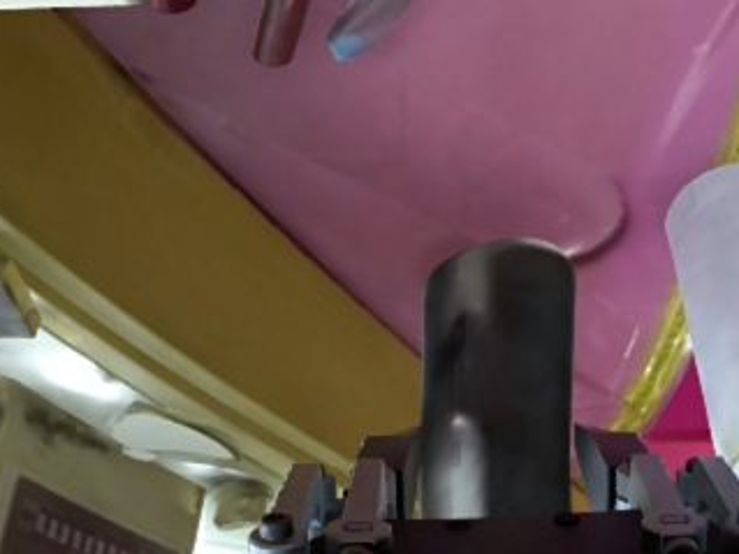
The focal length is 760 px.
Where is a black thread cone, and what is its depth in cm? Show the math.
Location: (529, 334)
Endpoints: (421, 376), (571, 379)
Apparent size = sqrt((571 - 421)^2 + (379 - 376)^2) = 150 px
True size ≈ 4.6 cm
Depth = focal length * true size / apparent size = 760 * 4.6 / 150 = 23.3 cm
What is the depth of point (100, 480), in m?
0.23
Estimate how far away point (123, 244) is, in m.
0.20
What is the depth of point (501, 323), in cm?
22.2
